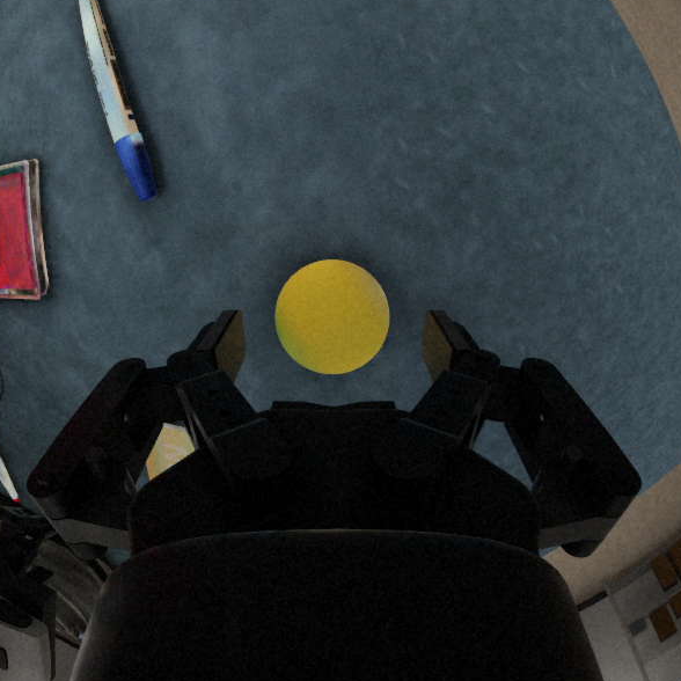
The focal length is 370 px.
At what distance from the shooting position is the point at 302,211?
16.9 centimetres

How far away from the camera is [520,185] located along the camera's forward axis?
163mm

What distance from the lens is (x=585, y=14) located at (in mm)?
113

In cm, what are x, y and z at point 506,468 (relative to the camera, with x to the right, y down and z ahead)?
(12.8, 9.9, 25.6)

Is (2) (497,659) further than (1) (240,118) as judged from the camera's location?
No

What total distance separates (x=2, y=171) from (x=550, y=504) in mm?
286

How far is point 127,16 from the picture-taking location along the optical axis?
0.374 feet

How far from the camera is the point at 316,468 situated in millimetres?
71

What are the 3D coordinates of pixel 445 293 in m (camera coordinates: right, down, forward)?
(0.055, -0.025, 0.190)

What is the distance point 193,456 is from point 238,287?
0.416 feet

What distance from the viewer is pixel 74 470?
0.063 metres

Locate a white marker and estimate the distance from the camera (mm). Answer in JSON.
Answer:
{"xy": [95, 42], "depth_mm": 109}

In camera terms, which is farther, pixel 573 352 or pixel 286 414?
pixel 573 352

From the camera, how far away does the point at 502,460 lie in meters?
0.251

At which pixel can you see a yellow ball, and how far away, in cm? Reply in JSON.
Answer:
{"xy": [348, 321], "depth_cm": 14.2}

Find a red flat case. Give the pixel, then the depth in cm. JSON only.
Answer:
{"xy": [6, 212], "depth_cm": 14.6}

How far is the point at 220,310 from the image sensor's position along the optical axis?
0.191 meters

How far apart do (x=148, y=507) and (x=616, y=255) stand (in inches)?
9.92

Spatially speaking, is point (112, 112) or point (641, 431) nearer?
point (112, 112)

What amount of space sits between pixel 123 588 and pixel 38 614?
0.263 meters
